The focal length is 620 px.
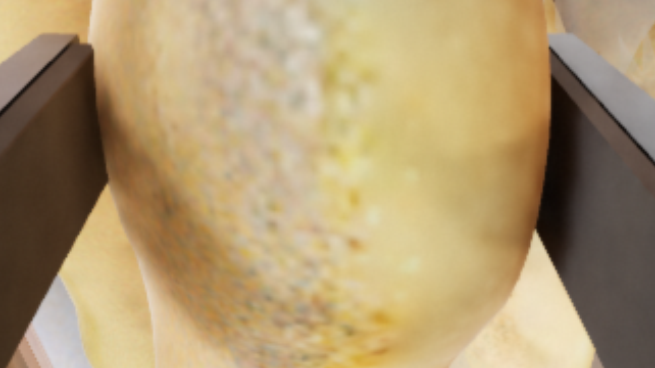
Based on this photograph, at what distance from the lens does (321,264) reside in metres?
0.051

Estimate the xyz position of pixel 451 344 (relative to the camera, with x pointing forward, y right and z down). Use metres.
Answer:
(0.062, 0.012, 0.016)

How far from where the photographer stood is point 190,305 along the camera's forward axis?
0.217ft

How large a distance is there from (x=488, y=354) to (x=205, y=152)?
115 mm

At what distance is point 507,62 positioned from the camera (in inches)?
1.91

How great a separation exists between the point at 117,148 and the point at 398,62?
33mm

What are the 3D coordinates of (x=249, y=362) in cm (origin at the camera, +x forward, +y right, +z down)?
(6.6, -0.8, 1.9)

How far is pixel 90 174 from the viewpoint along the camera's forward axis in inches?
2.63

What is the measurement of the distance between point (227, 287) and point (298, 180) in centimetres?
1.5

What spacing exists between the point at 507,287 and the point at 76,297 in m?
0.122

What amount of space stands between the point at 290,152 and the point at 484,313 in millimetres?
25

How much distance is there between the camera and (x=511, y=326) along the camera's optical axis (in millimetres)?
143

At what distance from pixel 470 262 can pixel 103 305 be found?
0.384ft

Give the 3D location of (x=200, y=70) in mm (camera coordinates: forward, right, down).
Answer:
(51, -10, -9)

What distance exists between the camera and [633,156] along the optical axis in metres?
0.046

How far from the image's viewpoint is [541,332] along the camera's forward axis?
0.469 ft

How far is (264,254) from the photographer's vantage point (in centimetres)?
5.3

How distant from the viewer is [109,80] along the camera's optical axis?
0.063 metres
